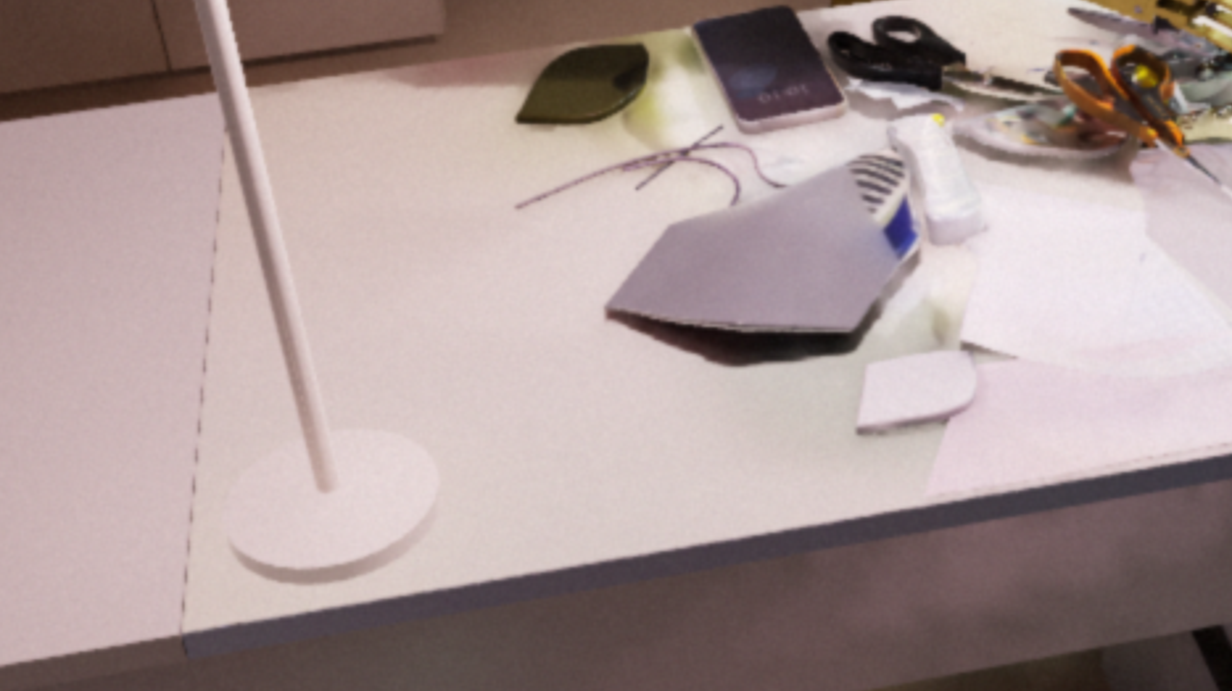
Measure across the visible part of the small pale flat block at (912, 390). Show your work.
True span ≈ 6.9 cm
Edge pixels: (860, 398), (975, 381)
Span in the image = √((975 − 860)² + (398 − 381)²) = 116 px
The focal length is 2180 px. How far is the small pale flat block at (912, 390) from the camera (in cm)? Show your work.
Depth = focal length × true span / span in the image = 2180 × 6.9 / 116 = 129.7 cm
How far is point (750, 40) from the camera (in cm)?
165.2
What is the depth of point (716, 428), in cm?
128.1
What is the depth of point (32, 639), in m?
1.158
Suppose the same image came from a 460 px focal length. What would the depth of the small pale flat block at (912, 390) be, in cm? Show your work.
Depth = focal length × true span / span in the image = 460 × 6.9 / 116 = 27.4 cm
